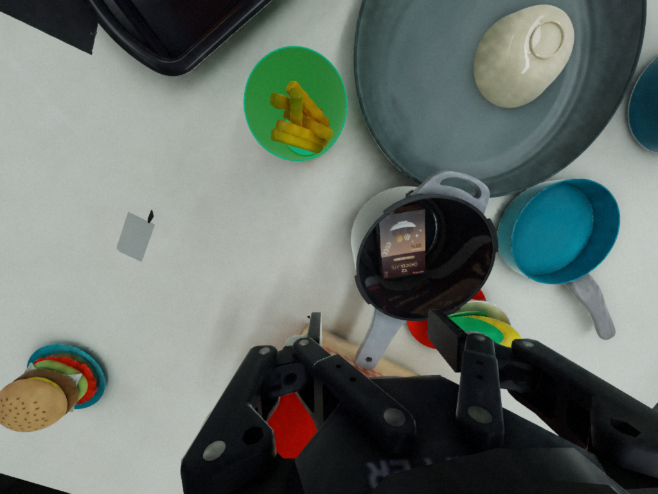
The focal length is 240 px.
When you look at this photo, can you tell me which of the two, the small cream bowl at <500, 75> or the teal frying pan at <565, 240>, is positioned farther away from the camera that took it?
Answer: the teal frying pan
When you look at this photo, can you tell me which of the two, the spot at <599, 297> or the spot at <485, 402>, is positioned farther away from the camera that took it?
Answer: the spot at <599, 297>
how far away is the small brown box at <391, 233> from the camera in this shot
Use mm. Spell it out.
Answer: two hundred forty-seven millimetres
